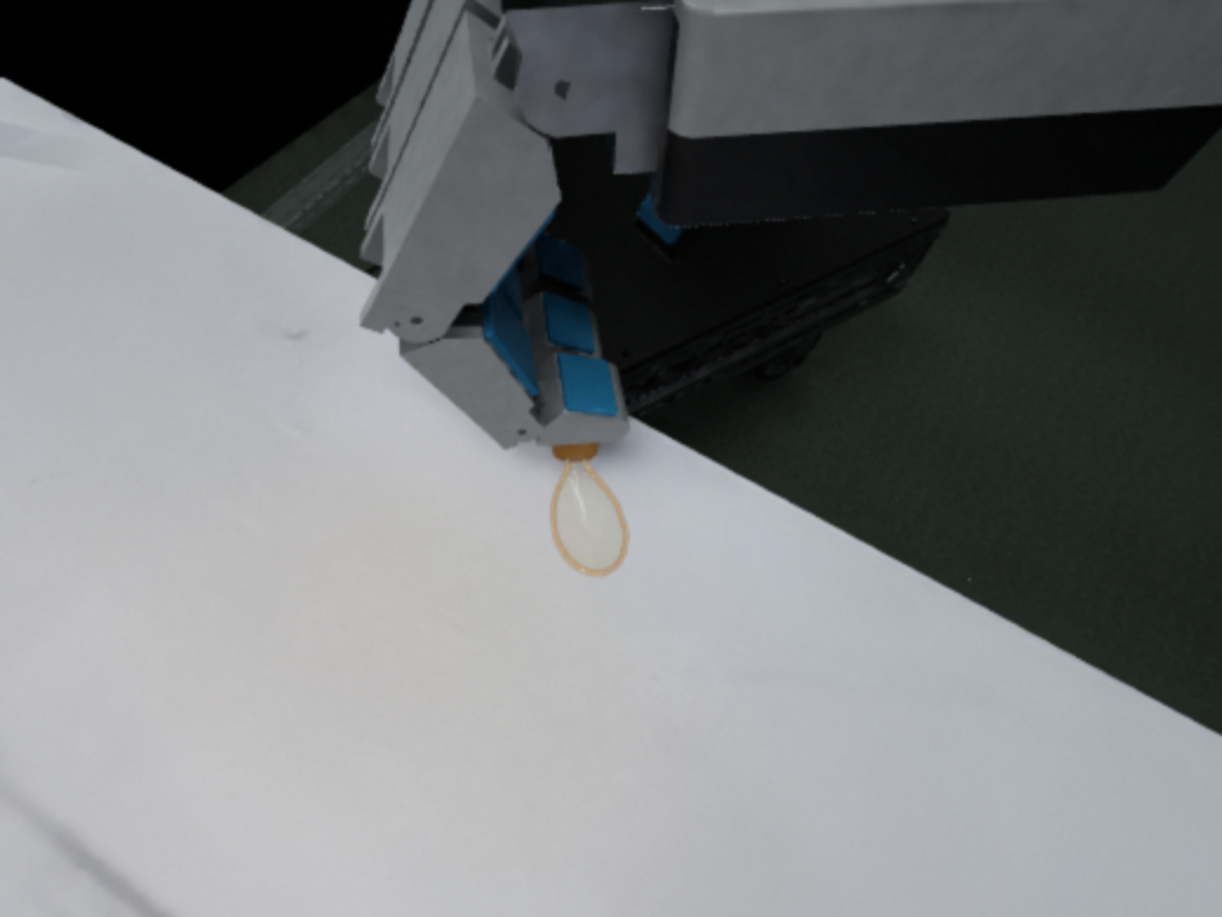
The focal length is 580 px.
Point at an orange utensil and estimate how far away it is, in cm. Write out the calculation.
Position in the image: (581, 534)
Endpoints: (550, 520), (616, 498)
Span in pixels = √((616 - 550)² + (520 - 498)²) = 70 px
Real span ≈ 2.7 cm
Distance from the camera = focal length · real span / span in pixels = 580 · 2.7 / 70 = 22.4 cm
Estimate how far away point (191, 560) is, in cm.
20.5
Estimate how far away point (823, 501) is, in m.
0.992
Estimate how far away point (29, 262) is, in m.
0.262
